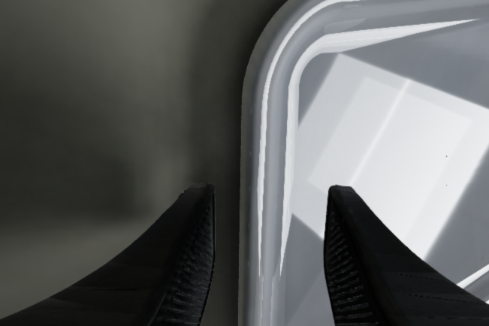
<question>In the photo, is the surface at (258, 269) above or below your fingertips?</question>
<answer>below</answer>
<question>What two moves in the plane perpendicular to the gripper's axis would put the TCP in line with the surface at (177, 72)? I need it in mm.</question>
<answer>24 millimetres to the left; 38 millimetres up</answer>
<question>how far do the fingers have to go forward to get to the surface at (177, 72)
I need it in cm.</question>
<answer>0.9 centimetres</answer>
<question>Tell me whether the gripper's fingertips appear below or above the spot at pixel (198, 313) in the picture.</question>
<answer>above</answer>
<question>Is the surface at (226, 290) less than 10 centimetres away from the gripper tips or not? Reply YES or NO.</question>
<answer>YES</answer>
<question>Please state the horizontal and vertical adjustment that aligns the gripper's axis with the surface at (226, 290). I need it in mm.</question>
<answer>15 millimetres to the left; 43 millimetres down</answer>
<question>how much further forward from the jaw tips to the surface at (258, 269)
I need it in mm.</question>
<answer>10 millimetres</answer>
